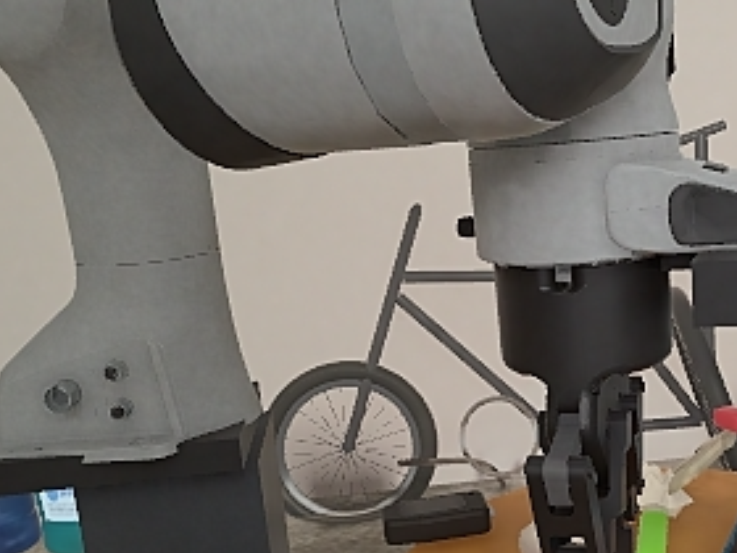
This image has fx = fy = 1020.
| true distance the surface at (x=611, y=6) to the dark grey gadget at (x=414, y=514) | 0.38 m |
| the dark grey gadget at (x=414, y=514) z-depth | 0.61 m |
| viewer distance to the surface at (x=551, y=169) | 0.38 m |
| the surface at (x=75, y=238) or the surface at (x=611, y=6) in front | the surface at (x=611, y=6) |
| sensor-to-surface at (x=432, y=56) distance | 0.30 m |
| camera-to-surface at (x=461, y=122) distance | 0.32 m |
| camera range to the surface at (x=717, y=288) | 0.36 m |
